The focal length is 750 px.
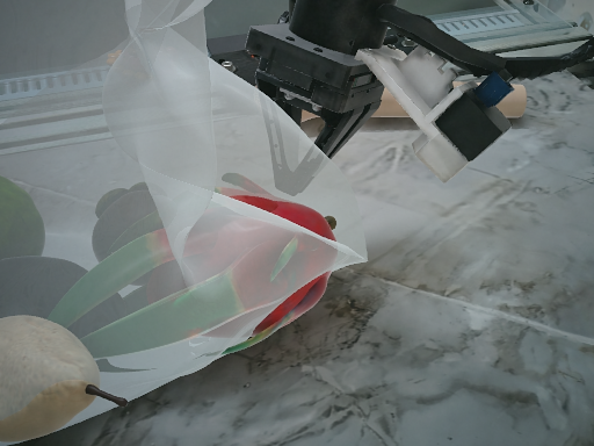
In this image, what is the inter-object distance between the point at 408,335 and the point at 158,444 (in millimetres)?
165

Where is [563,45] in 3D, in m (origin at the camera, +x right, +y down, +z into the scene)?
(0.276, -0.183, 0.774)

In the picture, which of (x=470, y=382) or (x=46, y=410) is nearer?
(x=46, y=410)

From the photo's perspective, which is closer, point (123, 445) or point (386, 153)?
point (123, 445)

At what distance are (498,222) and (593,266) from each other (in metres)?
0.073

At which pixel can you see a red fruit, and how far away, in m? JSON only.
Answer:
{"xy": [291, 306], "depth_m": 0.423}

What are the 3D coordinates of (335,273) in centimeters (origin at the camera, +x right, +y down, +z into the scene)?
(2.6, 3.4, 50.7)

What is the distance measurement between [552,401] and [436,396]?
0.218 ft

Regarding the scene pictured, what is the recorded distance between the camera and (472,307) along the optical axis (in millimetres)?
485

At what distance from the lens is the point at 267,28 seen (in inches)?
16.82

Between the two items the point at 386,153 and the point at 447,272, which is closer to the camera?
the point at 447,272

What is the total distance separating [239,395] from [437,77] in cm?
21.4

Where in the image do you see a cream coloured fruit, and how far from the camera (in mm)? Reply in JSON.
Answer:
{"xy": [71, 394], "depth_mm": 357}

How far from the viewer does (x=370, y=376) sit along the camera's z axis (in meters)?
0.440

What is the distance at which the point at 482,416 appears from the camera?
1.378 feet

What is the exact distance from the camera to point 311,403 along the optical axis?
16.72 inches

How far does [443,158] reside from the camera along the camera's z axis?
423 mm

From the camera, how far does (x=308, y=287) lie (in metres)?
0.424

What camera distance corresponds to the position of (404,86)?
0.422 metres
